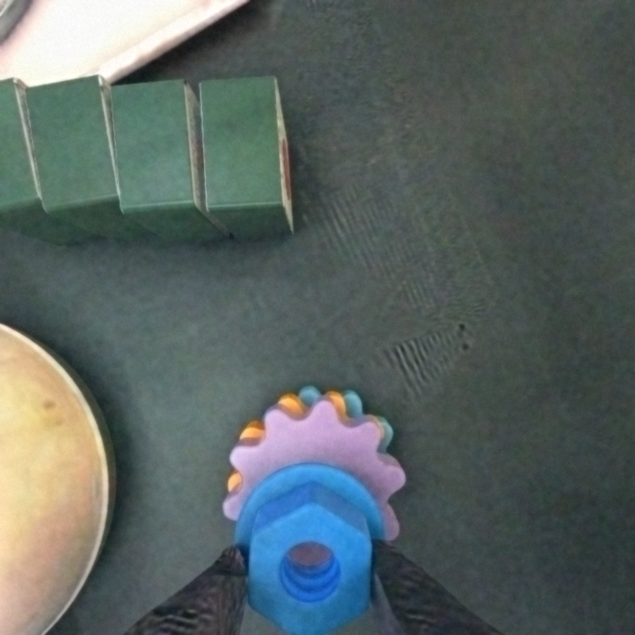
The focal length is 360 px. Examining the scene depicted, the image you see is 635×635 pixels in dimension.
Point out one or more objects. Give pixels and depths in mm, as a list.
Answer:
- dark green block [243,124]: 98 mm

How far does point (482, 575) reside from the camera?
13.1 centimetres

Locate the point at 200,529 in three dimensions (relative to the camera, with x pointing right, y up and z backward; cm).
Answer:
(-4.3, -7.8, -13.2)

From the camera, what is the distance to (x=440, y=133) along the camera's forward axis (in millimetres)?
135

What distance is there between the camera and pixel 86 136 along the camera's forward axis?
0.321 ft

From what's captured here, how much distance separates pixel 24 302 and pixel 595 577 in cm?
23.3

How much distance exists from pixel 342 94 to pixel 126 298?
11.2 cm

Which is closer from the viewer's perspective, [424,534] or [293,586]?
[293,586]

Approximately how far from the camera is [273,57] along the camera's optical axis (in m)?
0.14

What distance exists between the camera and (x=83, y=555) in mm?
113

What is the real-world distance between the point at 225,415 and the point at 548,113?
6.52 inches

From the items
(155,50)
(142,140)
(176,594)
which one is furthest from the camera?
(155,50)

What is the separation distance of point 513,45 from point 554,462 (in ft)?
0.52

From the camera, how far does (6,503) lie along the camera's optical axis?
0.297ft

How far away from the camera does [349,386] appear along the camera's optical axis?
133mm

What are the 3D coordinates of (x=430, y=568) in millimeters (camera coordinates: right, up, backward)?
(41, -91, -131)

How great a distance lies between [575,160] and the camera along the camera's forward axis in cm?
13.5
